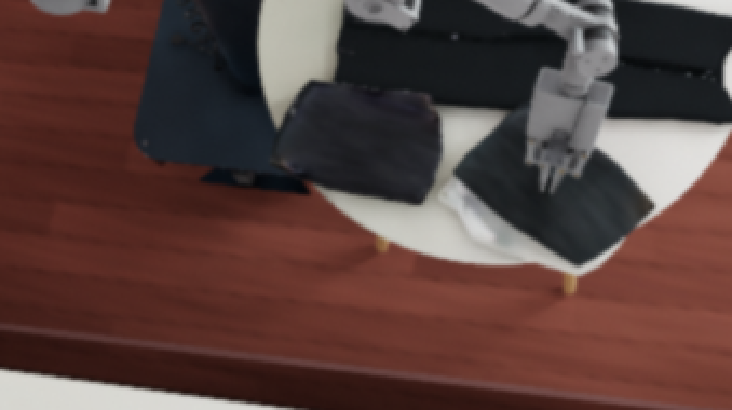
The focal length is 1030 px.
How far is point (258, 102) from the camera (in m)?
2.256
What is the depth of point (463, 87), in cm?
165.6
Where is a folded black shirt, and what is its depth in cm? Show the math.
Pixel: (376, 145)
Endpoints: (281, 125), (442, 152)
Size in the image = √((442 − 281)² + (152 − 125)²) = 163 px
Physical size ≈ 26.2 cm
Depth = focal length × physical size / size in the image = 1030 × 26.2 / 163 = 165.6 cm
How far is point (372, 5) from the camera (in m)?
1.057
